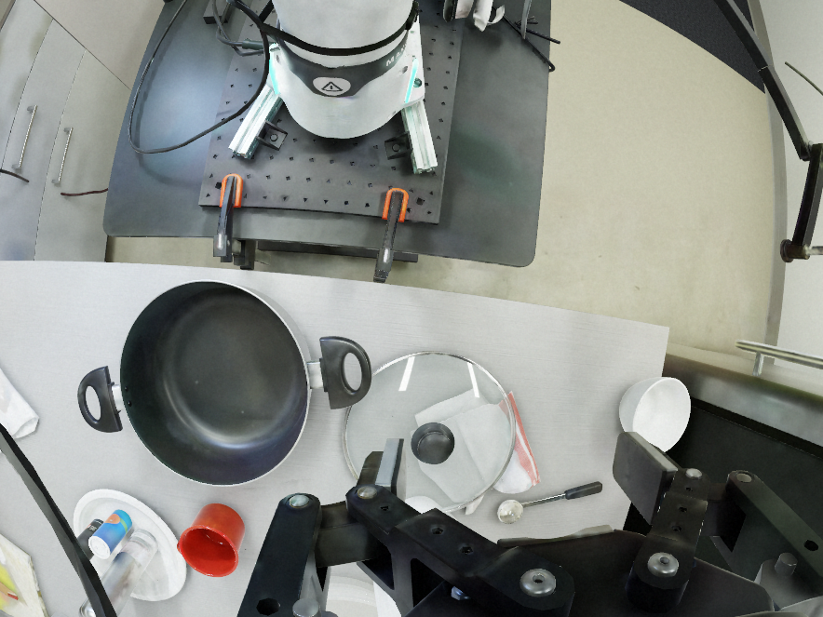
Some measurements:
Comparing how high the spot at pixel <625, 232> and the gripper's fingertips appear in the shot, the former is higher.
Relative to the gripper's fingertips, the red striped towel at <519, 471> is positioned 0.090m right, 0.225m down and 0.377m forward.
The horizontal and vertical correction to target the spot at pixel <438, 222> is 0.027m left and 0.124m up.
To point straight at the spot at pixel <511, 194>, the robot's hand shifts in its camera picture up.
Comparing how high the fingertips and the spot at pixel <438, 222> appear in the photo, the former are lower.
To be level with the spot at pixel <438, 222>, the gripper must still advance 0.359m.
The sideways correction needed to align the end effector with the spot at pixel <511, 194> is 0.069m right.
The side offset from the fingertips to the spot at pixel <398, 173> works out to 0.076m left.
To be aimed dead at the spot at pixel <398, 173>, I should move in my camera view up.
